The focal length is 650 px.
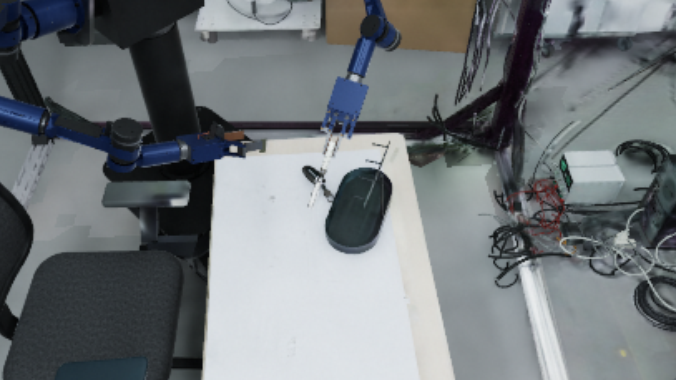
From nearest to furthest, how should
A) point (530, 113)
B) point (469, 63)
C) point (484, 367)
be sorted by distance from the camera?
1. point (484, 367)
2. point (530, 113)
3. point (469, 63)

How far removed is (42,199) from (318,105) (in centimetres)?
131.3

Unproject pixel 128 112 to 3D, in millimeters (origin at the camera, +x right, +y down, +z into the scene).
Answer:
(-1011, -377, 3057)

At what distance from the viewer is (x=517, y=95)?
2.67m

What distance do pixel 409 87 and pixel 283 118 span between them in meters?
0.64

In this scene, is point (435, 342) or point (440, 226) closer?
point (435, 342)

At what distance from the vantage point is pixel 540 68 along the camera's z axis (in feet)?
10.68

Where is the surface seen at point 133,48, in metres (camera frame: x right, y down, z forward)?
(-0.597, -0.413, 1.850)

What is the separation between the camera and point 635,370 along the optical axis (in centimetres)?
223.1

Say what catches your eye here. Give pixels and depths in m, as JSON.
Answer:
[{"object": "power supply", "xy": [597, 188], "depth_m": 2.601}, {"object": "black holder", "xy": [347, 234], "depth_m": 1.794}, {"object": "office chair", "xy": [92, 322], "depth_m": 1.830}]

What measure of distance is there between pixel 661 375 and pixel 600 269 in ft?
1.39

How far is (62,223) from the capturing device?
261.6 cm

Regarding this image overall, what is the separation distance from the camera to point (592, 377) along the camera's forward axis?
2.21 metres

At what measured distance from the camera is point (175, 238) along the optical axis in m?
2.04

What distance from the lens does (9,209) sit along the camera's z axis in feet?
5.86

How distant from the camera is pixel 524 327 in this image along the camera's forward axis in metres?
2.33

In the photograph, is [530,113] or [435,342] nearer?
[435,342]

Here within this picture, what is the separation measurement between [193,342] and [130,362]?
0.80m
